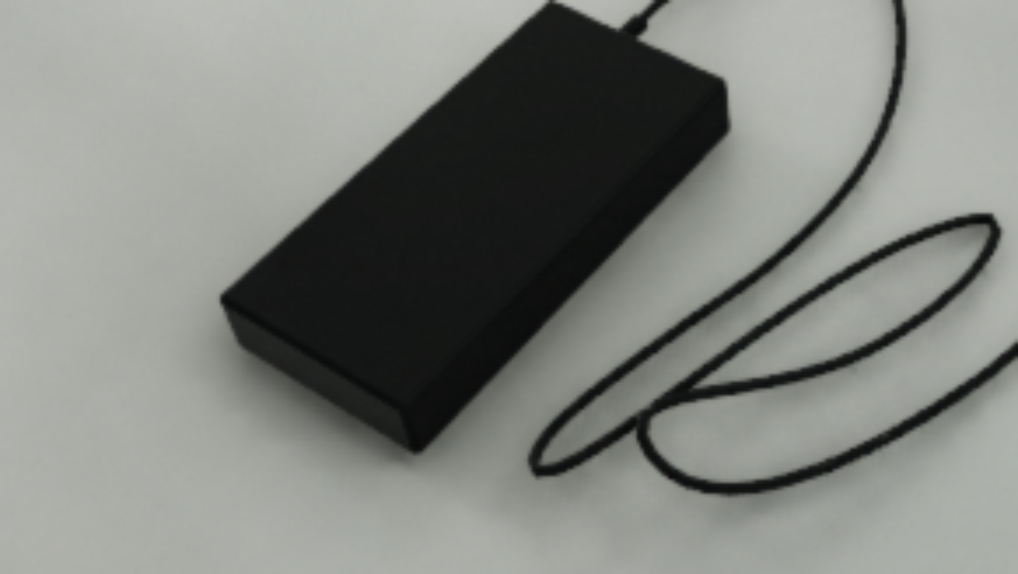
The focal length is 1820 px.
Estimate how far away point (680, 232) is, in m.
0.692
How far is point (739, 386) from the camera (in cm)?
61.2
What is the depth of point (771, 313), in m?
0.664
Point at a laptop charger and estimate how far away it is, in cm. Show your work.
Position in the image: (533, 145)
Edges: (306, 388), (648, 45)
Apparent size = √((648 - 306)² + (388 - 45)²) = 484 px
Real size ≈ 18.7 cm
Depth = focal length × real size / apparent size = 1820 × 18.7 / 484 = 70.3 cm
